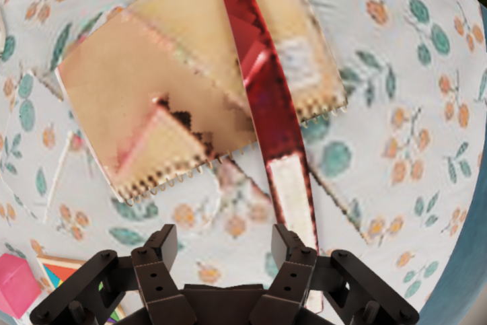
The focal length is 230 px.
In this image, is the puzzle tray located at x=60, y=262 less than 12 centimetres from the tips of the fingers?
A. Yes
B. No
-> B
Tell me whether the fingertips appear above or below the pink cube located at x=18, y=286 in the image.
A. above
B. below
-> A
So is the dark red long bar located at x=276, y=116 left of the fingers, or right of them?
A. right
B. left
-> A
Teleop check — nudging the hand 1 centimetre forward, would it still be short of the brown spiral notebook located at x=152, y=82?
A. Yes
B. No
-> A
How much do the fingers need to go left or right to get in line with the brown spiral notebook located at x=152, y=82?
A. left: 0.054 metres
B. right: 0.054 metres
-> A
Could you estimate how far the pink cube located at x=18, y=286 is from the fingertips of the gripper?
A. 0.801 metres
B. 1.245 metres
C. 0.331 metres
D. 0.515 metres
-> C
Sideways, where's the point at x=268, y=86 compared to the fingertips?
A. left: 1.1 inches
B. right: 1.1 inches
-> B
